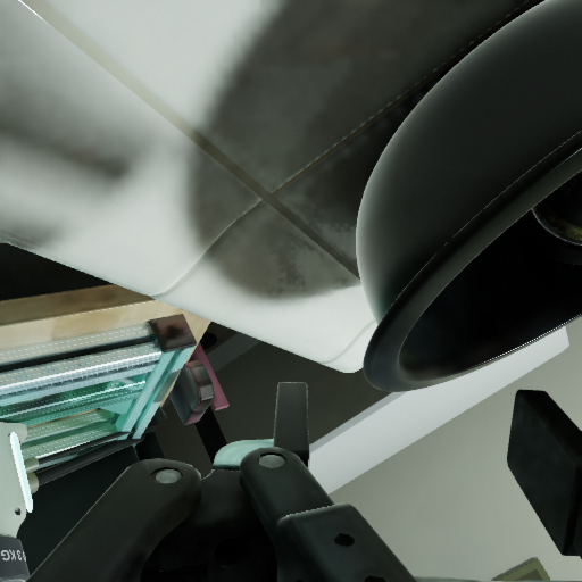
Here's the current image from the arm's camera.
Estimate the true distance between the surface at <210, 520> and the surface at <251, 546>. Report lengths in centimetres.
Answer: 1.0 centimeters
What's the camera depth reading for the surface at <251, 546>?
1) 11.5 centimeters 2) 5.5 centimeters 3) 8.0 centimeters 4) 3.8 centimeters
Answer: 1
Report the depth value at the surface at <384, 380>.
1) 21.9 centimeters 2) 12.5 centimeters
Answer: 1
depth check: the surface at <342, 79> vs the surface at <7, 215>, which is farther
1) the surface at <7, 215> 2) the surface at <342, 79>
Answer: 2
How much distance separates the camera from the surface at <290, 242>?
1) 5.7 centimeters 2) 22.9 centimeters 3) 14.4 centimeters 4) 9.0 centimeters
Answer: 2
